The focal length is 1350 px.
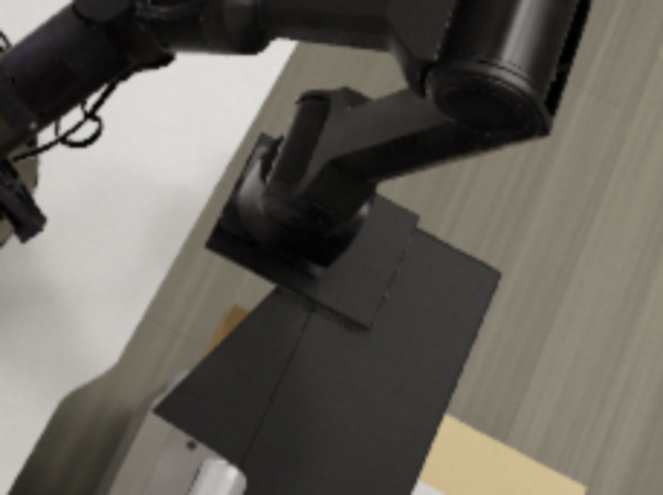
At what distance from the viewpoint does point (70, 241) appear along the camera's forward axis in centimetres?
109.7

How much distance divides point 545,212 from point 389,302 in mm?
978

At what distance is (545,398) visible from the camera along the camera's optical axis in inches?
78.58

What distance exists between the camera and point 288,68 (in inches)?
78.53

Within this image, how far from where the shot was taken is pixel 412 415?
111.3cm

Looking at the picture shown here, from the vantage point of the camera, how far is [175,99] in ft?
3.771

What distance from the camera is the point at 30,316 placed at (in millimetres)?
1074

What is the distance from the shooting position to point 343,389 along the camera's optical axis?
43.33 inches

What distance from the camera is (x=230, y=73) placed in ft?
3.836

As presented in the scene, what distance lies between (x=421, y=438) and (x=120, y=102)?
14.77 inches

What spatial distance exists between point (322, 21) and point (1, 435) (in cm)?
48.0

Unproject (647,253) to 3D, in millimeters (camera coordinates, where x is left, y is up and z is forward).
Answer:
(-474, -7, 2095)

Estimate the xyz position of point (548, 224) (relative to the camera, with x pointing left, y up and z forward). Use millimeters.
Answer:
(-323, 36, 2059)

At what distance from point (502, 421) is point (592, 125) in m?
0.486

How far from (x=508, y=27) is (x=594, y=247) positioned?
1.415 meters

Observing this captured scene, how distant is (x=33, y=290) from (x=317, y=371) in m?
0.239

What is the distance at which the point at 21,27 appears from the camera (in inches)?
44.26

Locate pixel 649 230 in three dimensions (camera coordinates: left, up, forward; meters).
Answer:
(-0.481, 0.028, 2.105)
